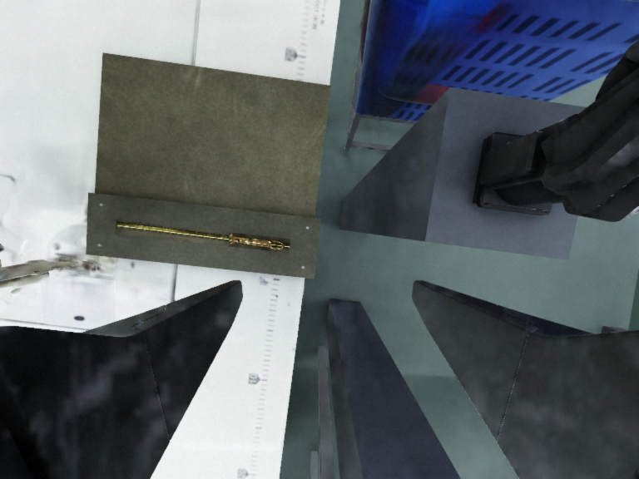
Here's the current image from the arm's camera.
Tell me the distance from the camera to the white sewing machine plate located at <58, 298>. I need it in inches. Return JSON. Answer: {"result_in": 7.3}
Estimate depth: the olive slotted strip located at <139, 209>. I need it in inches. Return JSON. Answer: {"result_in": 7.0}
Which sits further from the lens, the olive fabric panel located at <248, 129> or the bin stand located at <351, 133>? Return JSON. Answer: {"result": "bin stand"}
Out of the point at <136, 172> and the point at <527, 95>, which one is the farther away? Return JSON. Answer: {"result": "point at <527, 95>"}
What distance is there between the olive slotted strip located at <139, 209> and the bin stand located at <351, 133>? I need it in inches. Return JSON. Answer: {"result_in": 25.9}
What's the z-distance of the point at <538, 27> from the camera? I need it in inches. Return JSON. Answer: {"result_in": 9.8}
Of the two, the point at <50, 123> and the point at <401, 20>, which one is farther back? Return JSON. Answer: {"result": "point at <401, 20>"}
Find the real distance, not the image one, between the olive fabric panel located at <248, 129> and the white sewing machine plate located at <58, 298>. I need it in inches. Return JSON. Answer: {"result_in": 9.2}
